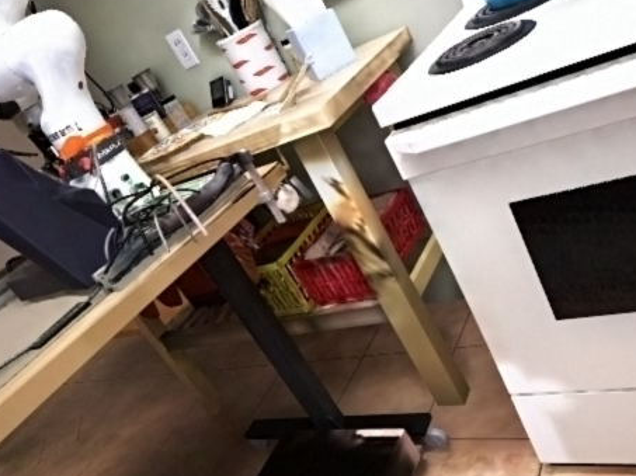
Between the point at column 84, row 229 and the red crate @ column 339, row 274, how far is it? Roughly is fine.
0.7 metres.
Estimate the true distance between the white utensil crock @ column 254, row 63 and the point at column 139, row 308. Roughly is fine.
1.0 metres.
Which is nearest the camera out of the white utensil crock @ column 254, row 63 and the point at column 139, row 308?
The point at column 139, row 308.
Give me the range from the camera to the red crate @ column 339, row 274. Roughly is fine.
1.7 metres.
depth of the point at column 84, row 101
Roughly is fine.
1.3 metres.
